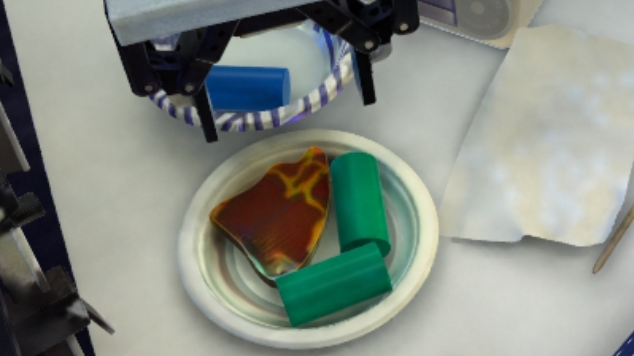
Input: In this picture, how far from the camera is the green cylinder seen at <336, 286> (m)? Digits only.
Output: 0.647
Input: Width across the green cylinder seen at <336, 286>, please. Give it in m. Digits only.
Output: 0.029
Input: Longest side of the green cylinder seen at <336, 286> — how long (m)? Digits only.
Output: 0.059
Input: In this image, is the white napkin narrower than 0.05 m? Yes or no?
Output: No
